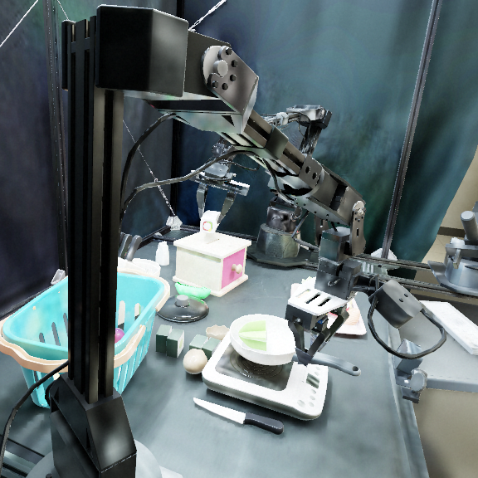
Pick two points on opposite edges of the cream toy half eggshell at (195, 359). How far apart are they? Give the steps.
Physical span ~ 4.1 cm
Opposite edges: (195, 348), (195, 374)
Span in the image = 374 - 348 = 26 px
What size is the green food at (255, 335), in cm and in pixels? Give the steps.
Physical span ~ 4.7 cm
Opposite edges: (239, 335), (267, 335)
Span in the image = 267 - 239 = 28 px
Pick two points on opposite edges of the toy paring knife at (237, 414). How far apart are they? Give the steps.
Physical span ~ 13.2 cm
Opposite edges: (194, 401), (283, 429)
Span in the image = sqrt((283 - 194)**2 + (429 - 401)**2) = 93 px
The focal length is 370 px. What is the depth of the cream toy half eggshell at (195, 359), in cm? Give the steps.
Distance from the camera = focal length * physical span / span in the image = 370 * 4.1 / 26 = 58.3 cm
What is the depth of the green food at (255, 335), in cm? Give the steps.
Distance from the camera = focal length * physical span / span in the image = 370 * 4.7 / 28 = 62.1 cm
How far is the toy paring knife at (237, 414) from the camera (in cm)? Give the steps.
Distance from the camera = focal length * physical span / span in the image = 370 * 13.2 / 93 = 52.5 cm
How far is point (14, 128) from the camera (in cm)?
71.4
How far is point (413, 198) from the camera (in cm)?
115.5
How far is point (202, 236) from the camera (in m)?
1.00
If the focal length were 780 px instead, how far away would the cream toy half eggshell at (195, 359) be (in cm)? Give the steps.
Distance from the camera = focal length * physical span / span in the image = 780 * 4.1 / 26 = 123.0 cm
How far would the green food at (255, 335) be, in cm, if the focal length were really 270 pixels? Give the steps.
Distance from the camera = focal length * physical span / span in the image = 270 * 4.7 / 28 = 45.3 cm
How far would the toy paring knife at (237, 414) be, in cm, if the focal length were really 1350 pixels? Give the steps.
Distance from the camera = focal length * physical span / span in the image = 1350 * 13.2 / 93 = 191.6 cm
